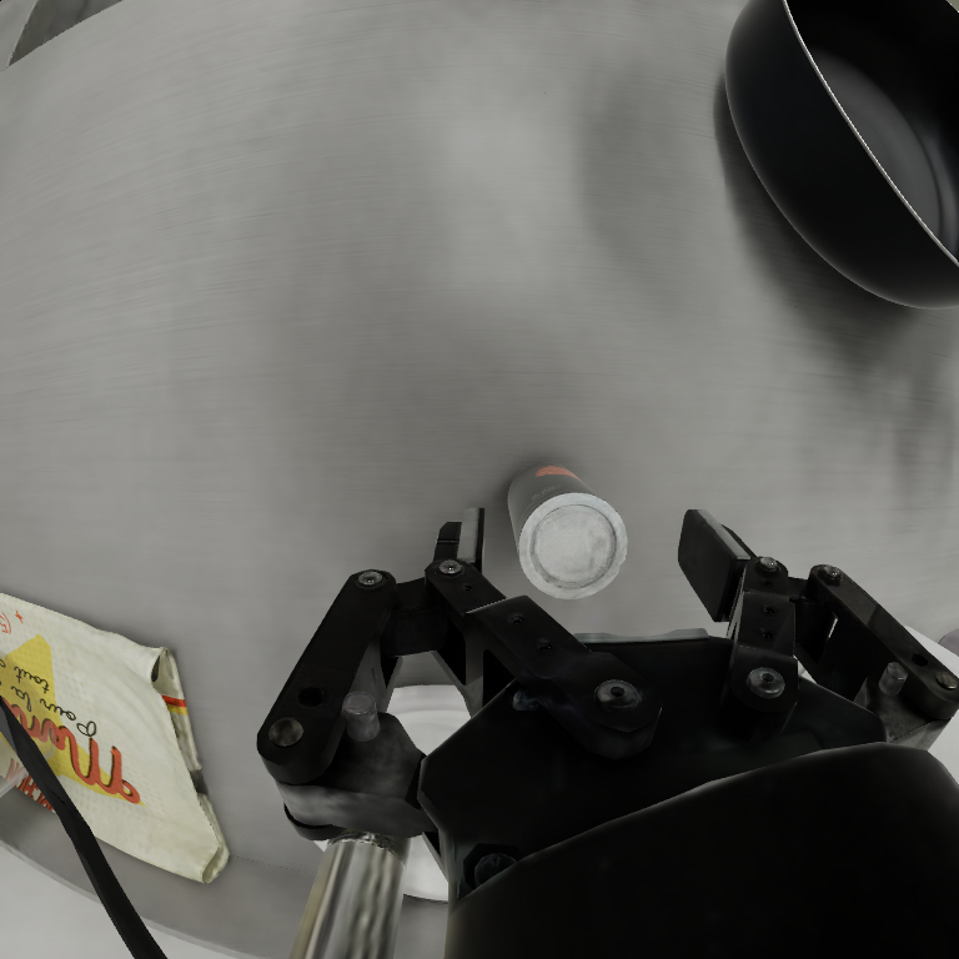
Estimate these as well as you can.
In the wrist camera image, the vertical offset of the spot at pixel (536, 61) from the gripper's pointing line is 23.1 centimeters up.
Relative to where the gripper currently aims, the printed towel near (109, 741) lies 35.4 centimeters to the left and 24.2 centimeters down.
I need to move sideways to line up with the spot at pixel (593, 416), and the move is 2.3 centimeters to the right.
